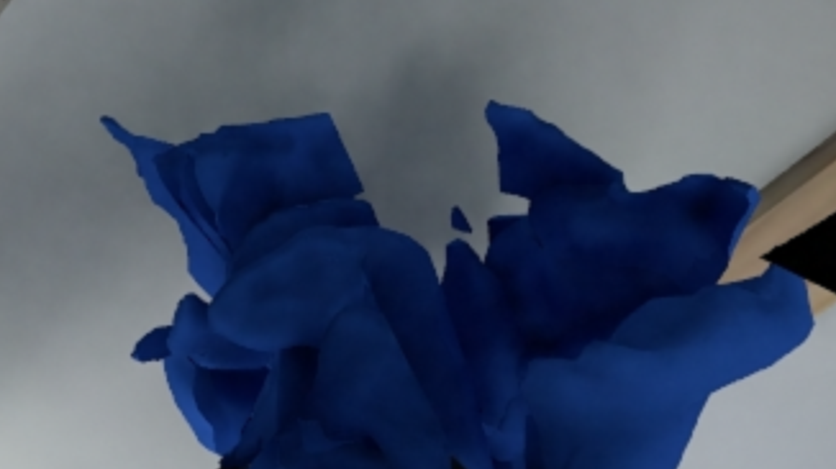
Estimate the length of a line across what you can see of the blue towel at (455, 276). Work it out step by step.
True size ≈ 14.3 cm
Opposite edges: (204, 445), (616, 169)
Size in the image = √((616 - 204)² + (445 - 169)²) = 496 px
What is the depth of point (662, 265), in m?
0.11
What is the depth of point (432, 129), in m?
0.24
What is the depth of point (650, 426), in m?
0.07
